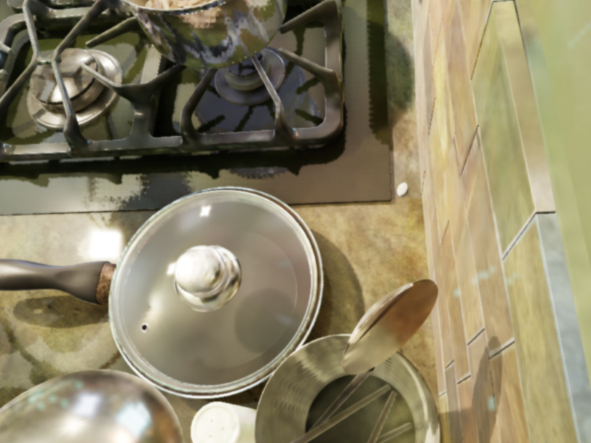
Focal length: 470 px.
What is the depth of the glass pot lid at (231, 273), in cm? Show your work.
True size ≈ 19.0 cm
Opposite edges: (137, 368), (290, 215)
Size in pixels = √((290 - 137)² + (368 - 215)²) = 216 px
Depth = focal length · true size / size in pixels = 470 · 19.0 / 216 = 41.3 cm
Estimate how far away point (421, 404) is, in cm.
30.4
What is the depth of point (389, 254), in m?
0.47
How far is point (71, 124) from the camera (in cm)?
50.3
